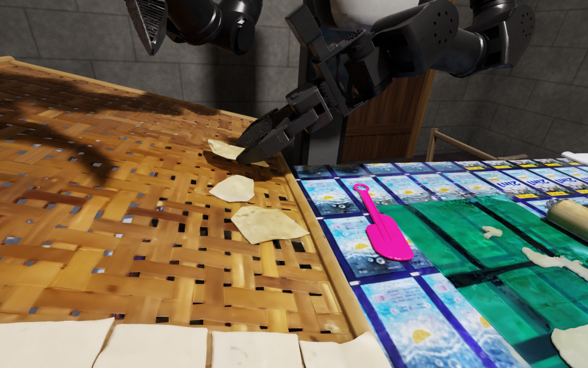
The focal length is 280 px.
- Estimate depth: the woven bamboo tray at pixel (66, 290). Use centimetres. Digits only.
= 20.5
- Tell me the distance from the viewpoint to the rolling pin at pixel (571, 213). Use centimetres. Digits only.
= 42.5
- The pink plastic spatula at pixel (392, 244) and the flat dough sheet at pixel (215, 146): which of them is farther from the lens?
= flat dough sheet
